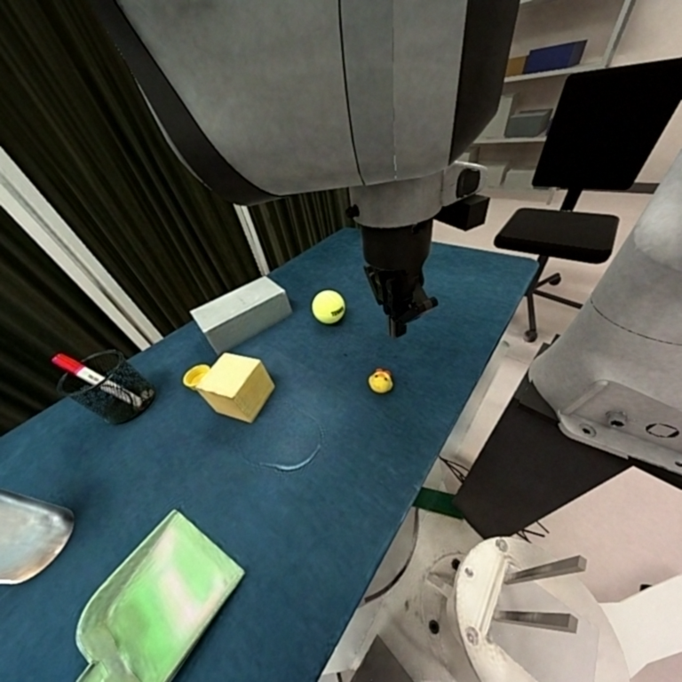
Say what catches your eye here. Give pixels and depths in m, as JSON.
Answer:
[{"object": "yellow-green tennis ball", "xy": [327, 303], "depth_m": 0.506}, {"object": "light green dustpan", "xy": [182, 589], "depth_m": 0.273}, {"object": "grey box", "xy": [233, 308], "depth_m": 0.527}, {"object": "black pen cup", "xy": [146, 397], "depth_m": 0.469}, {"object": "yellow cube", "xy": [230, 392], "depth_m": 0.363}]

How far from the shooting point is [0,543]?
26.5 centimetres

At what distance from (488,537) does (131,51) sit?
1.049 metres

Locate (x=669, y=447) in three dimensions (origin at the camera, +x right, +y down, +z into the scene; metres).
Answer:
(0.366, 0.118, 0.288)

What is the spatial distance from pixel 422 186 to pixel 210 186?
6.27 inches

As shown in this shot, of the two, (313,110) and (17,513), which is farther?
(17,513)

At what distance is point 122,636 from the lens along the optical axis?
0.830ft

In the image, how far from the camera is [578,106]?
1.130 m

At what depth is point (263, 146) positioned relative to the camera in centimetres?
12.8

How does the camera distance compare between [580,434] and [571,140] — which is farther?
[571,140]

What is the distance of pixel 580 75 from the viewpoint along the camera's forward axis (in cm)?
108.1

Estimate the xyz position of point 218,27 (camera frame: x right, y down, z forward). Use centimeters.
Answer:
(-5.0, -12.7, 10.4)

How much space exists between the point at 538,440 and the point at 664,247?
295mm

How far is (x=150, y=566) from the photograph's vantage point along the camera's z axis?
29.0cm

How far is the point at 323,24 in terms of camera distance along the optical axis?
9.7cm

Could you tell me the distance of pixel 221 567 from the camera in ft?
0.925

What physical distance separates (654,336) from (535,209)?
5.104 feet

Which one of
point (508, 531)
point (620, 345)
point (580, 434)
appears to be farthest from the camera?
point (508, 531)
